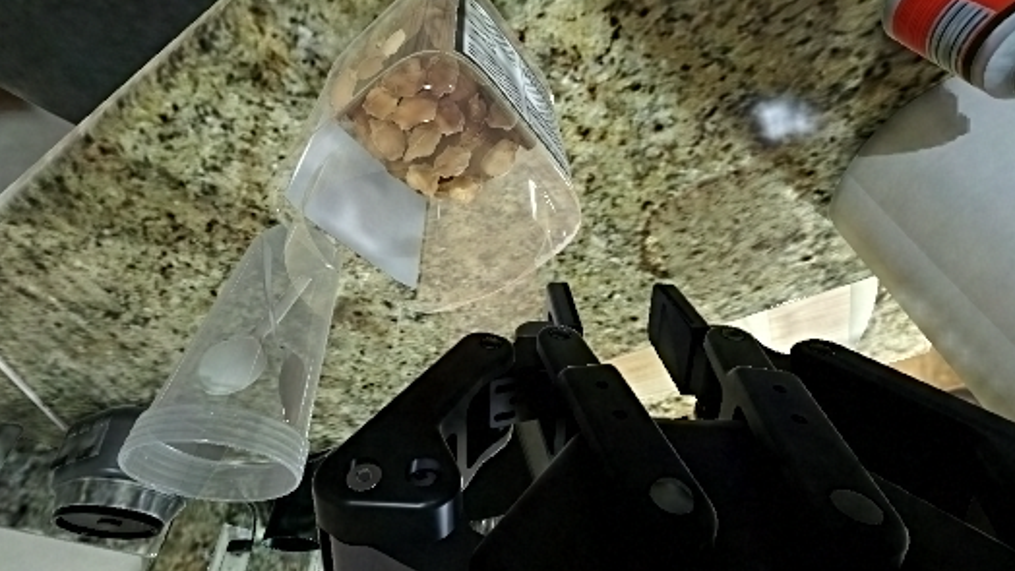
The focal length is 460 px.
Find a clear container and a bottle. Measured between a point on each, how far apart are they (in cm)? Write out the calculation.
Clear container: pixel (432, 62), depth ≈ 16.6 cm
Bottle: pixel (967, 18), depth ≈ 23.1 cm
Offset in the image plane ≈ 26.3 cm
Depth offset = 23.1 − 16.6 = 6.5 cm
Distance = √(offset in the image plane² + depth offset²) = √(26.3² + 6.5²) = 27.1 cm
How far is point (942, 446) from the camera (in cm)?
9.0
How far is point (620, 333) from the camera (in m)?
0.515
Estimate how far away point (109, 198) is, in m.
0.369
